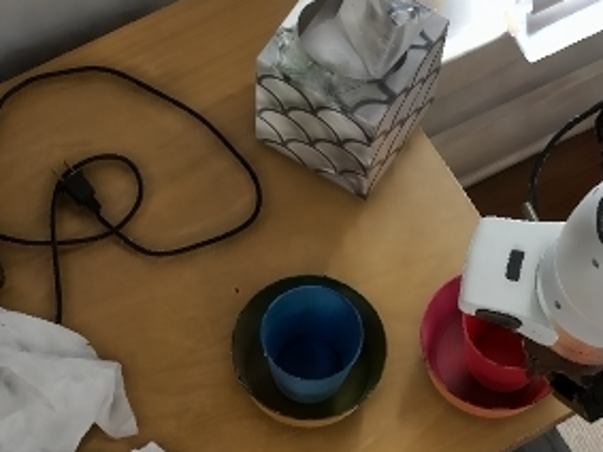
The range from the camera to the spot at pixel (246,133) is 146cm.
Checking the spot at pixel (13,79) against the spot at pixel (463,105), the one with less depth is the spot at pixel (13,79).
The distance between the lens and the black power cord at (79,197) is 141cm.
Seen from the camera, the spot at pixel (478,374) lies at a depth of 135cm.
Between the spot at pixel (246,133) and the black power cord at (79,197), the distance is 15cm.
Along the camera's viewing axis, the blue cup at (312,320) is 136cm out.
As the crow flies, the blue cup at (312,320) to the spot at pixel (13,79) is 34cm.
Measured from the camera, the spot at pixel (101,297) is 140cm away.
